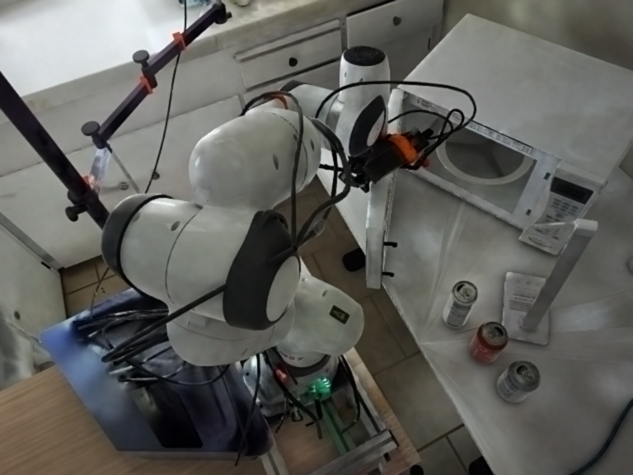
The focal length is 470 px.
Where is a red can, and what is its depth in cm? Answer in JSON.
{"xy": [486, 353], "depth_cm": 104.7}
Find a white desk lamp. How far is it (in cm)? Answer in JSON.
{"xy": [529, 322], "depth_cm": 109.8}
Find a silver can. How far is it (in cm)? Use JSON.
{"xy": [464, 291], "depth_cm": 104.6}
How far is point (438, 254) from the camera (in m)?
1.27
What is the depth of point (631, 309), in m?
1.15
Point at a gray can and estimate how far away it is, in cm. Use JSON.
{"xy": [515, 390], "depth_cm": 98.7}
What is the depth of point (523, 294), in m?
1.18
